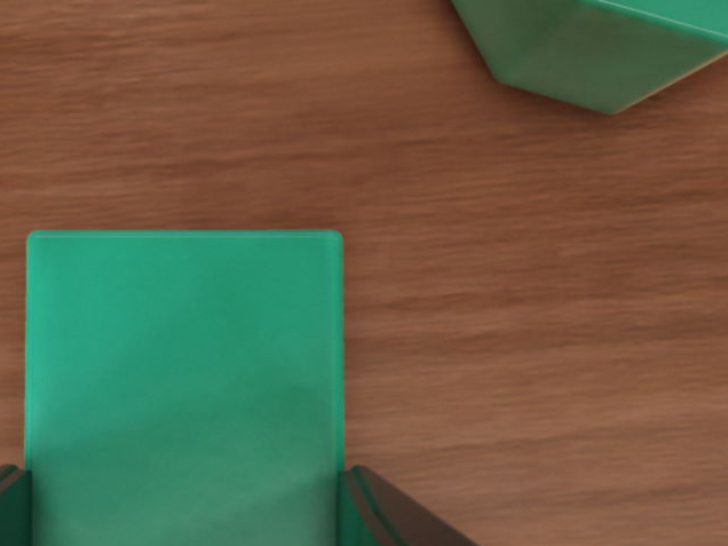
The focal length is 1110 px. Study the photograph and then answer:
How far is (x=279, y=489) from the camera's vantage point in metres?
0.096

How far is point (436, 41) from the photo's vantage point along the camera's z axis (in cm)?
14.8

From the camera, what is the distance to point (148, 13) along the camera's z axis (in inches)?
5.70

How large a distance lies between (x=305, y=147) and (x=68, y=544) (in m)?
0.068

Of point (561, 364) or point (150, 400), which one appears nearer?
point (150, 400)

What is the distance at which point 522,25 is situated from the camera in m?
0.127

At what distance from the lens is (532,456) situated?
0.484 ft

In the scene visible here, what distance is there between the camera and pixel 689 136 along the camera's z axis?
150 millimetres

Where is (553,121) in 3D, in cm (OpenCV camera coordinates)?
(2.5, -2.0, 14.9)

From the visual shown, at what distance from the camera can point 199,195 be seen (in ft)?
0.475

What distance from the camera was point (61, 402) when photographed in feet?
0.309

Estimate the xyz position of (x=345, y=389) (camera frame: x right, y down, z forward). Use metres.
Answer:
(-0.003, 0.015, 0.146)

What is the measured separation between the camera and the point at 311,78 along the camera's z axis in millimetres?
146

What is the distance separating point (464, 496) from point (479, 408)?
11 millimetres

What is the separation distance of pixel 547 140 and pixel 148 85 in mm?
53

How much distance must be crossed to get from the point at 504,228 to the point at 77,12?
6.4cm

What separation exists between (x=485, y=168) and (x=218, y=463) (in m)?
0.067

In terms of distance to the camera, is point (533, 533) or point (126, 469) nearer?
point (126, 469)

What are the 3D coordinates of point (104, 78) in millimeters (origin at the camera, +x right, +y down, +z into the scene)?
(-34, -26, 144)

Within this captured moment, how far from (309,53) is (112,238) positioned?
0.060 meters

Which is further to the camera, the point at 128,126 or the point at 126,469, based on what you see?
the point at 128,126
